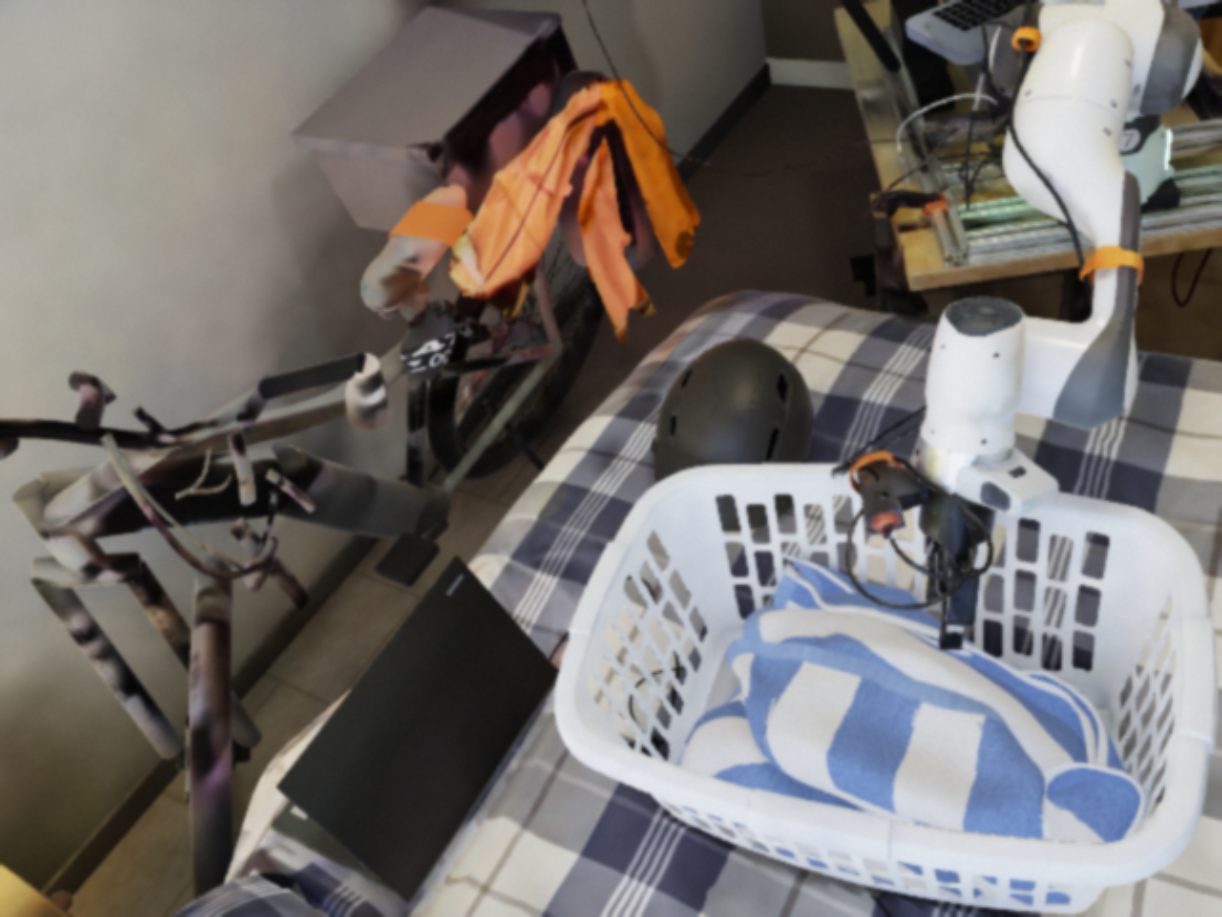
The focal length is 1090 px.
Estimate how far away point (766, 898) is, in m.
1.161
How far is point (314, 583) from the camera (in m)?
2.437
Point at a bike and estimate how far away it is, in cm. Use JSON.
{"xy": [149, 486], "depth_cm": 161.9}
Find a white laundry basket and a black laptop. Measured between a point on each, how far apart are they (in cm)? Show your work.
White laundry basket: pixel (701, 562), depth ≈ 133.1 cm
Black laptop: pixel (417, 780), depth ≈ 125.3 cm
Gap across the image ≈ 41.1 cm
Depth gap = 133.1 − 125.3 = 7.8 cm
Straight-line distance = √(gap across the image² + depth gap²) = √(41.1² + 7.8²) = 41.8 cm
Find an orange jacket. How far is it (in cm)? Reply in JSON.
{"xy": [510, 224], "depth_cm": 188.5}
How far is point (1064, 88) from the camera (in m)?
1.089
